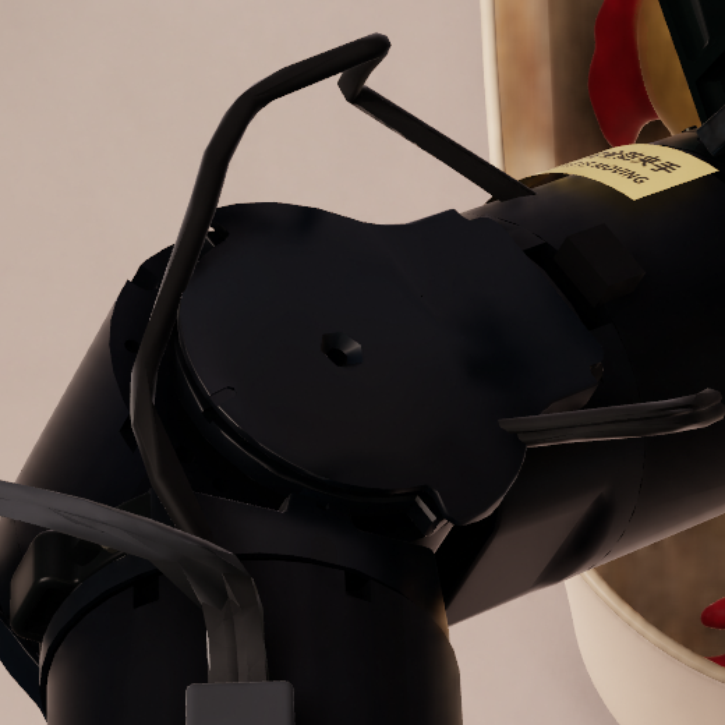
pixel 597,145 distance from viewpoint (cm) ... 101.8
sensor-to-pixel 674,674 distance (cm) ... 86.3
distance pixel 462,646 to pixel 135,396 (cm) ... 31.7
pixel 636,622 distance from pixel 183,400 (cm) ... 17.2
pixel 183,400 depth (cm) ... 69.0
distance from camera to pixel 181,168 (cm) ... 102.4
